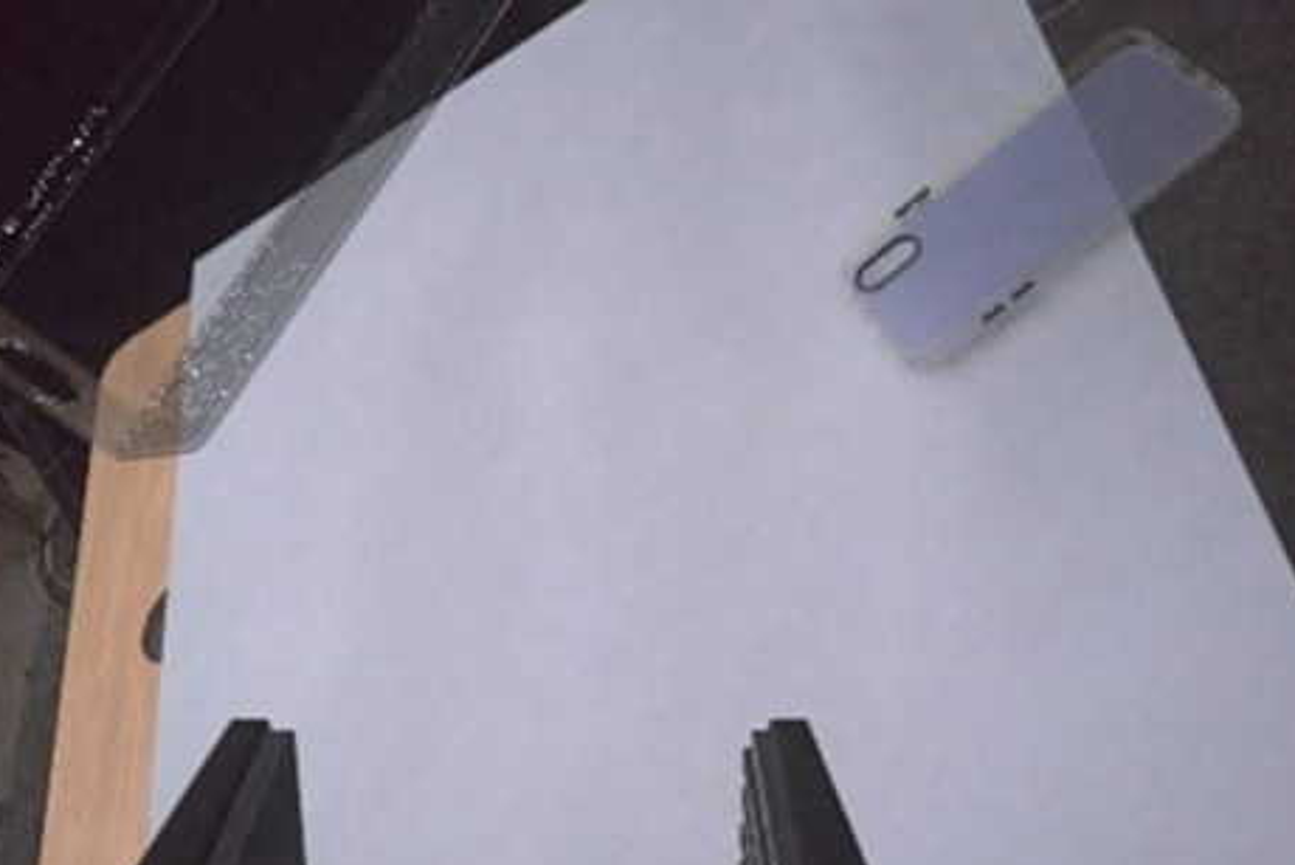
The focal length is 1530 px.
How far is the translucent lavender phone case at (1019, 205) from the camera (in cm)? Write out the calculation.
Physical span ≈ 15.1 cm
Edge pixels: (870, 325), (1193, 66)
Span in the image = √((1193 − 870)² + (325 − 66)²) = 414 px
Distance = focal length × physical span ÷ span in the image = 1530 × 15.1 ÷ 414 = 55.8 cm
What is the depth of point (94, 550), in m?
0.90
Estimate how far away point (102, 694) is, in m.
0.83
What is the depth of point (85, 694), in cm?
83.6
